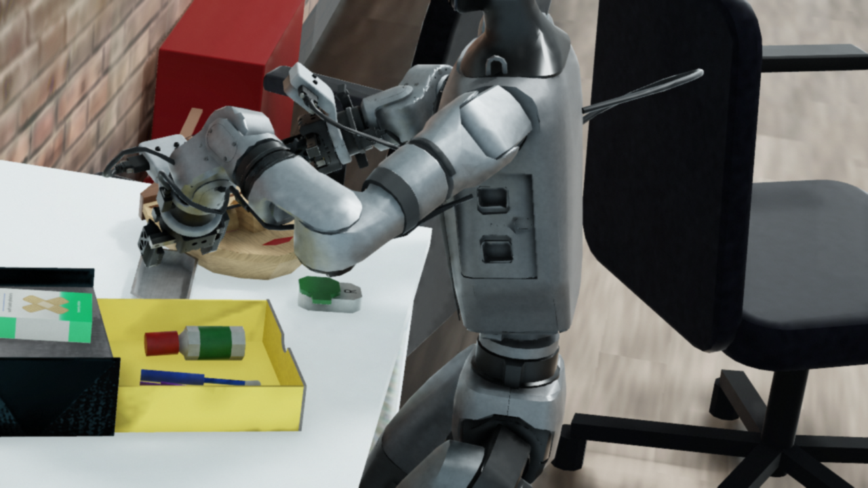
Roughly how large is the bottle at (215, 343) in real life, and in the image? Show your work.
Real size: about 6.6 cm
Edges: (179, 343), (245, 343)
Size in pixels = 245 - 179 = 66 px
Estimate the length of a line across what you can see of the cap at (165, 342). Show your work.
Real size: about 3.4 cm
Edges: (144, 344), (178, 342)
Size in pixels = sqrt((178 - 144)^2 + (344 - 342)^2) = 34 px
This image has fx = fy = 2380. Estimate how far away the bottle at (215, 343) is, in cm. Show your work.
Depth = focal length * real size / size in pixels = 2380 * 6.6 / 66 = 238.0 cm
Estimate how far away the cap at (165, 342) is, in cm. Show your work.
Depth = focal length * real size / size in pixels = 2380 * 3.4 / 34 = 238.0 cm
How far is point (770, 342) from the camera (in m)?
3.408
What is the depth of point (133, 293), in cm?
248.3
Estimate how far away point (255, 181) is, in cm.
218.9
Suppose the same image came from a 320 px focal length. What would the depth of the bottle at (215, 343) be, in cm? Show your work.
Depth = focal length * real size / size in pixels = 320 * 6.6 / 66 = 32.0 cm
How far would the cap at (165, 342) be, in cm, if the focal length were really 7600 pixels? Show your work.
Depth = focal length * real size / size in pixels = 7600 * 3.4 / 34 = 760.0 cm
